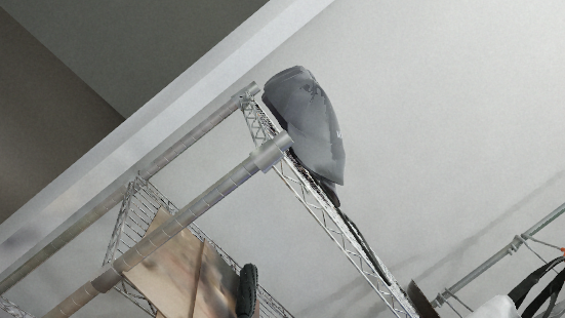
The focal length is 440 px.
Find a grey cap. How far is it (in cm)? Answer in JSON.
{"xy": [310, 128], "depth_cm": 73.3}
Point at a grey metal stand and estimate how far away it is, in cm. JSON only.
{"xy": [536, 227], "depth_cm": 166.4}
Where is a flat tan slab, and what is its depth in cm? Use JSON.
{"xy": [216, 299], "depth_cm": 86.5}
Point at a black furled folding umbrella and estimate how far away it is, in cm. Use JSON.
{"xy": [244, 297], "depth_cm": 90.7}
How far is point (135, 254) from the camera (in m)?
0.654
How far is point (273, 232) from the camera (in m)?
1.436
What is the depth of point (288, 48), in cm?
111.5
